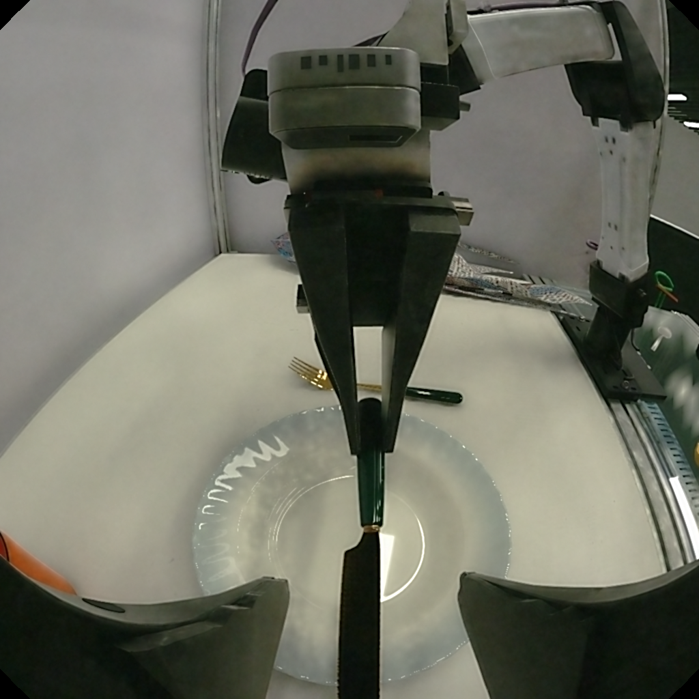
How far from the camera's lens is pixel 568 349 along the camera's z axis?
417mm

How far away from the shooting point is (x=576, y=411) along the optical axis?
31.4 centimetres

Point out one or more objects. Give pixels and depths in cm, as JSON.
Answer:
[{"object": "fork", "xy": [418, 391], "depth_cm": 33.2}, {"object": "knife", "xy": [366, 618], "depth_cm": 9.9}]

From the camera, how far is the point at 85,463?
9.45 inches

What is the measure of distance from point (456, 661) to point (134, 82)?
819 mm

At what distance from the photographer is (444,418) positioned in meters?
0.314

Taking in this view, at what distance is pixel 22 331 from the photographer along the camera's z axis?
278mm

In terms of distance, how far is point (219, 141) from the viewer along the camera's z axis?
0.606 metres

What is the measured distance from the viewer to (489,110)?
48.7 cm

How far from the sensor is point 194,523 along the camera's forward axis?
0.576ft

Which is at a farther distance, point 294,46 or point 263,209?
point 263,209

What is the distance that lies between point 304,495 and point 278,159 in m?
0.239

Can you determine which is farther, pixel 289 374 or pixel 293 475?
pixel 289 374

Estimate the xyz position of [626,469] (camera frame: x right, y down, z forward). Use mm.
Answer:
(291, 127, 239)

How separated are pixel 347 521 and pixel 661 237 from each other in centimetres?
182.7

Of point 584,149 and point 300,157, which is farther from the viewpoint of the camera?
point 584,149

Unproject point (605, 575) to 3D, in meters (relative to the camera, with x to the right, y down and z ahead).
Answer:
(0.207, 0.183, 0.160)

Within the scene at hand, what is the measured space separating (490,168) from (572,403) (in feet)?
1.630
